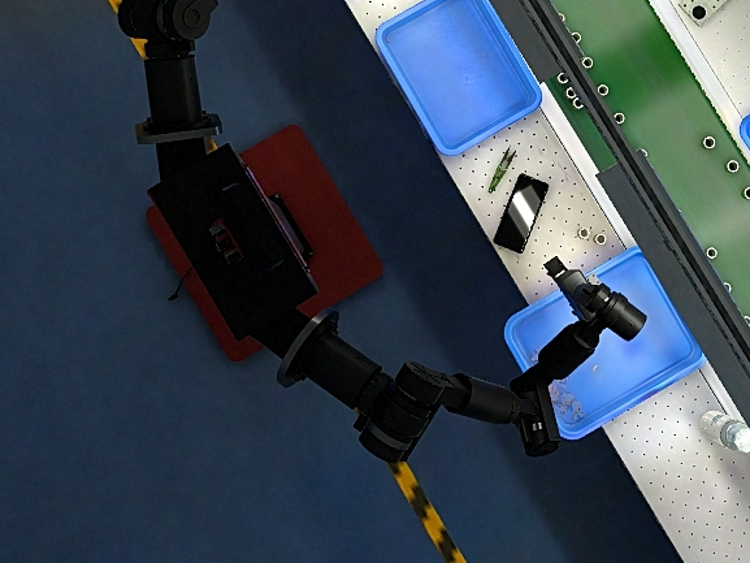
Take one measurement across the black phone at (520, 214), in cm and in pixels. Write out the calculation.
Actual span ≈ 16.5 cm
Edges: (507, 248), (535, 178)
Span in the image = √((535 - 507)² + (248 - 178)²) = 75 px
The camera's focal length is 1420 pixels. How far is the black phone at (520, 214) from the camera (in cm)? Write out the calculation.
Distance = focal length · actual span / span in the image = 1420 · 16.5 / 75 = 312.4 cm
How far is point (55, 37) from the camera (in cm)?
379.6
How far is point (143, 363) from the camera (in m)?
3.73
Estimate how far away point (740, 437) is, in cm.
285.8
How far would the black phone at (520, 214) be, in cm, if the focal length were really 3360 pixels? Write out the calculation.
Distance = focal length · actual span / span in the image = 3360 · 16.5 / 75 = 739.2 cm
